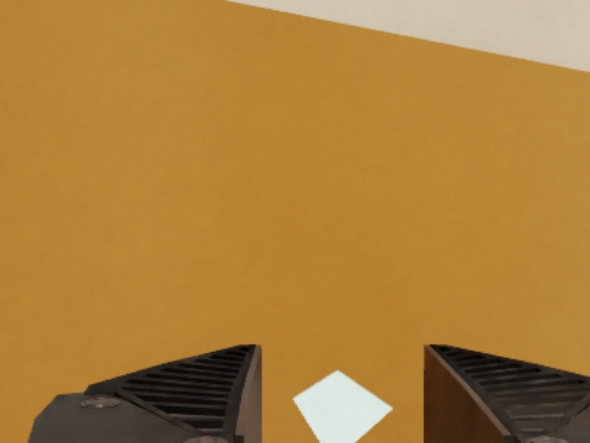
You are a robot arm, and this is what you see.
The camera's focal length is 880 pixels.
the point at (514, 153) depth: 18.8 centimetres.
the pale four-sided plate @ (340, 414) depth: 18.7 centimetres.
the point at (487, 381) depth: 14.3 centimetres.
the point at (387, 249) depth: 18.9 centimetres.
